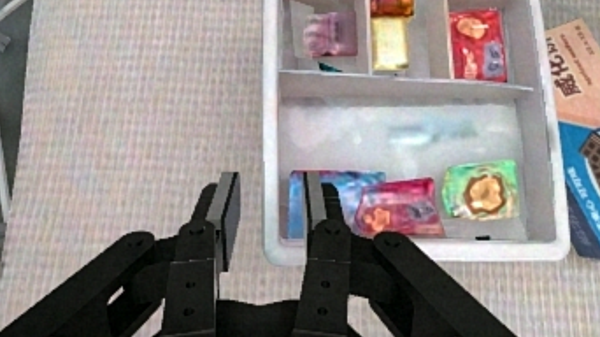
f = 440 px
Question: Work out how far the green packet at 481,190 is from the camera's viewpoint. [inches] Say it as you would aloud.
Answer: Ten inches.

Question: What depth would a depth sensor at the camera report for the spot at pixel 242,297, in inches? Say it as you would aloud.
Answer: Seventeen inches.

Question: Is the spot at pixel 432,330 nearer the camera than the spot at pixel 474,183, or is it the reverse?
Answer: The spot at pixel 432,330.

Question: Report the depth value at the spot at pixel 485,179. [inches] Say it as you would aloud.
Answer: Ten inches.

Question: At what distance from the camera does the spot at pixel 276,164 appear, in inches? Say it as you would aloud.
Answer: Eight inches.

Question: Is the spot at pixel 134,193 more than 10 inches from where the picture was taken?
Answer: Yes.

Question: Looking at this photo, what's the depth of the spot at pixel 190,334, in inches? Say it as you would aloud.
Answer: Four inches.

